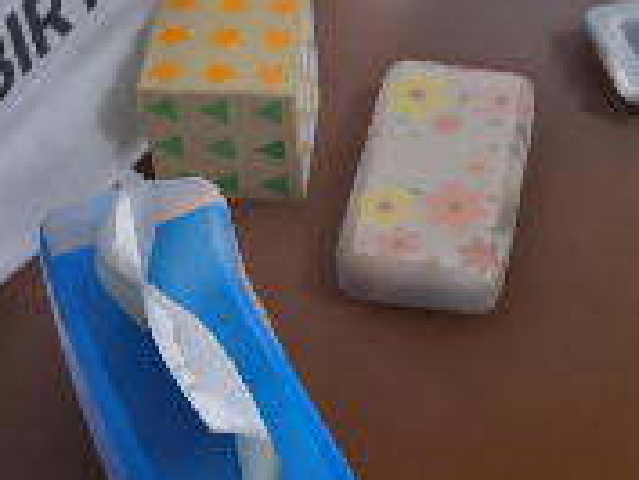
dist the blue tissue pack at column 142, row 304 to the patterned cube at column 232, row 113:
14.9 cm
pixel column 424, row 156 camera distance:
53.9 cm
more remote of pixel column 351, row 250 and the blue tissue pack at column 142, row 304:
Pixel column 351, row 250
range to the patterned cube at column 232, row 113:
52.5 cm
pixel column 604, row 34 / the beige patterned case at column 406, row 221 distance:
12.8 cm
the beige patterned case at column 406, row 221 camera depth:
51.9 cm
